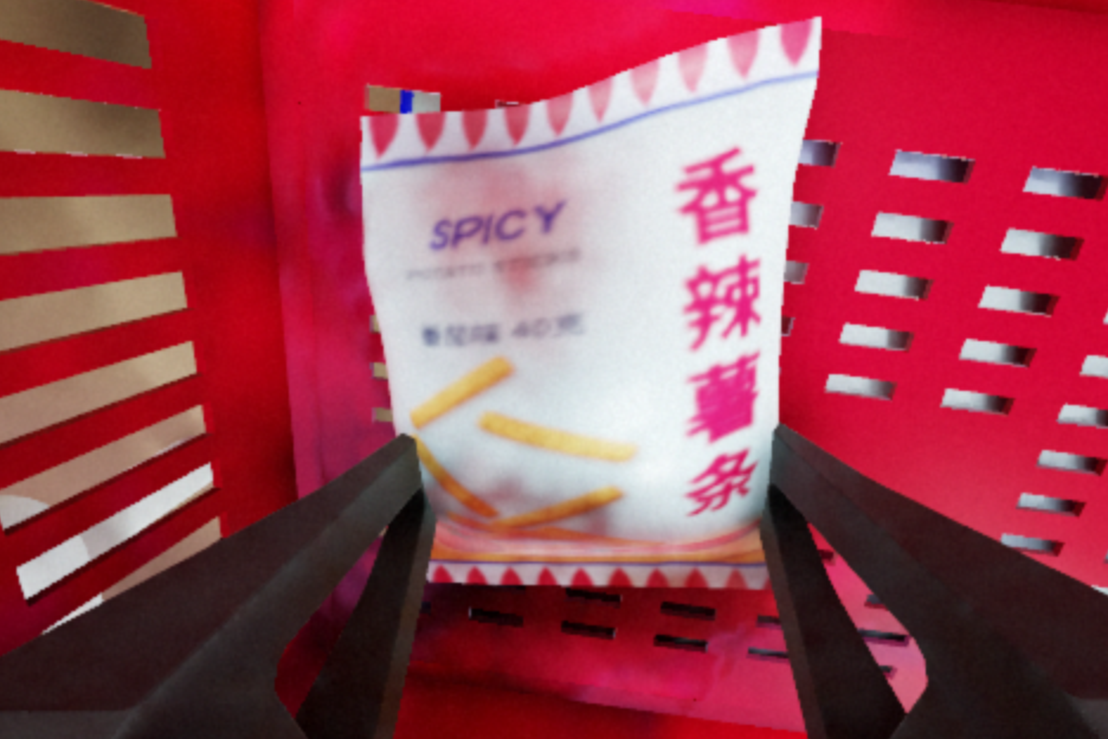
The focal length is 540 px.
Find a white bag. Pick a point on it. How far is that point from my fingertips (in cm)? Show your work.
Where the fingertips would meet: at (595, 440), depth ≈ 11.9 cm
White bag: at (588, 271), depth ≈ 9.2 cm
Forward = object depth − fingertip depth = 9.2 − 11.9 = -2.7 cm
Right of the fingertips ≈ -0.2 cm
Down from the fingertips ≈ -3.2 cm
Straight-line distance = √(forward² + right² + down²) = √((-2.7)² + (-0.2)² + (-3.2)²) = 4.2 cm
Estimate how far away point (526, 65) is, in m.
0.102
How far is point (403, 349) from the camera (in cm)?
10.0
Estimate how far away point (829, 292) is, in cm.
11.3
